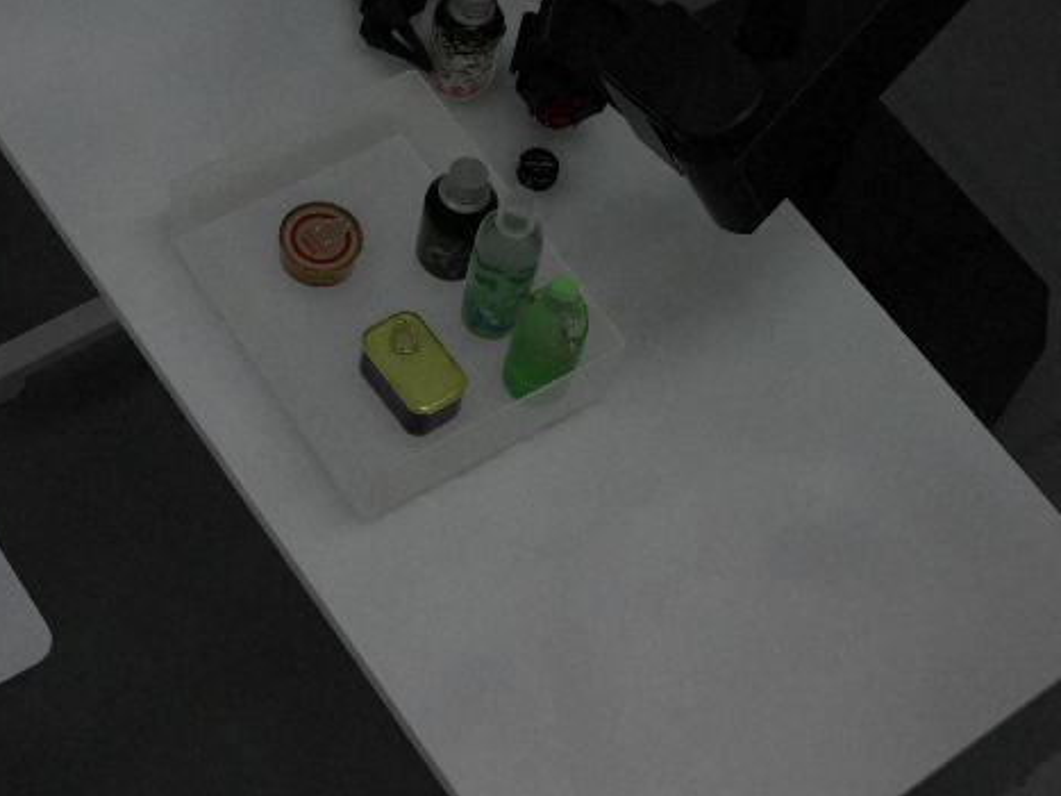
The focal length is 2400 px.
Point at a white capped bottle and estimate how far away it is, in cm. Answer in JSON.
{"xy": [512, 249], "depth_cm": 200.6}
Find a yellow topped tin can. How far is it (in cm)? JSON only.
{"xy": [425, 380], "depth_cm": 205.1}
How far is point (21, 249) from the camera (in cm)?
303.7
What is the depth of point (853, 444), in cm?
211.0
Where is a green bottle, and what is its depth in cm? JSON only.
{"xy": [564, 324], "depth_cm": 199.5}
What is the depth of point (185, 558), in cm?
283.6
